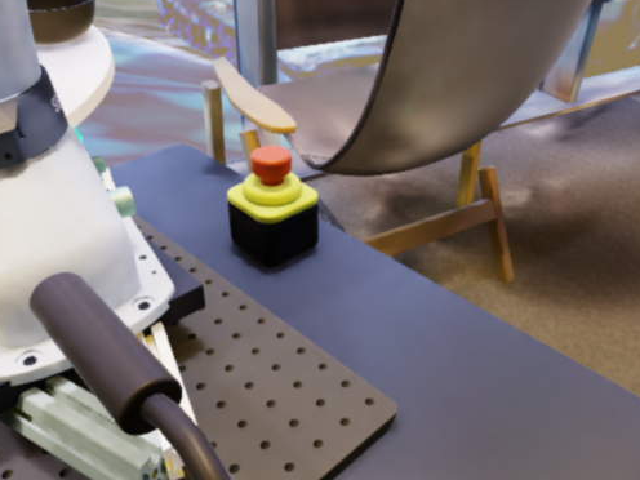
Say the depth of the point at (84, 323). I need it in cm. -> 32.4 cm.
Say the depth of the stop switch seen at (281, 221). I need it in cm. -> 57.5 cm.
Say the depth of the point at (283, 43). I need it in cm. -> 192.2 cm.
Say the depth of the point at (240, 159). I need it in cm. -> 227.9 cm.
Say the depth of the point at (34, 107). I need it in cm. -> 41.2 cm.
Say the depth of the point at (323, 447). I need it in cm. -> 41.5 cm.
